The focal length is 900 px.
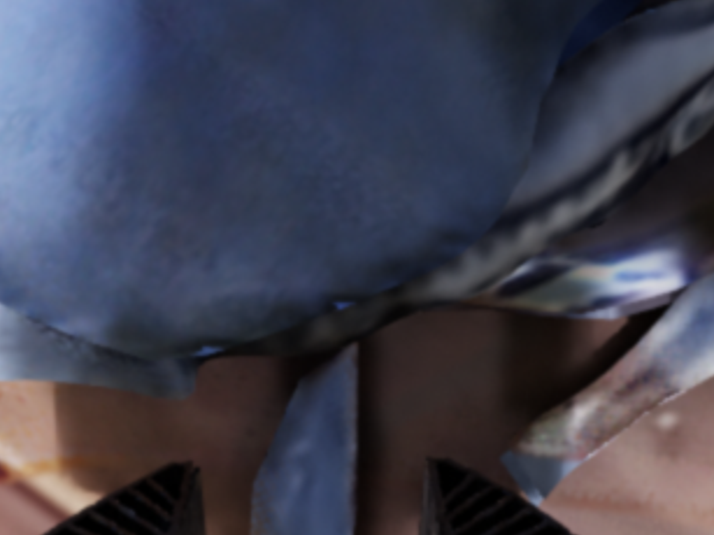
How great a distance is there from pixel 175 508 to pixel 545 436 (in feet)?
0.223

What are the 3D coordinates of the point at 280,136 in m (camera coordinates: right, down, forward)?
(-0.008, -0.013, 0.094)

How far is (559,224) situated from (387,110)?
1.30 inches

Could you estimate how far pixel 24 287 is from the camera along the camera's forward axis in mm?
97

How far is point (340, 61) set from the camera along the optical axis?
0.312ft

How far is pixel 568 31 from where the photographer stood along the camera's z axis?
0.302 feet

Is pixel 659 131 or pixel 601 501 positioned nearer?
pixel 659 131

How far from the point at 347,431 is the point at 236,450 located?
2.3cm

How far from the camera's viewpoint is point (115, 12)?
0.106m

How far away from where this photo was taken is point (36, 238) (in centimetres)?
9.7

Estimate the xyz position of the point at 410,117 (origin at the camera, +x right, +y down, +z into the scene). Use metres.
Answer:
(0.005, -0.015, 0.091)

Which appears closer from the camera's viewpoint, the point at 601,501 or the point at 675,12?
the point at 675,12

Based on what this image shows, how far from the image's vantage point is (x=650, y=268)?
15.2 cm

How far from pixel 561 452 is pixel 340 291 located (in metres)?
0.093

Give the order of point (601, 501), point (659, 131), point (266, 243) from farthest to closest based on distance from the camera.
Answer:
point (601, 501) > point (659, 131) > point (266, 243)

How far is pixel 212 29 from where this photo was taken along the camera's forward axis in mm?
101

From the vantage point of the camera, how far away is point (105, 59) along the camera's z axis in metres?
0.104
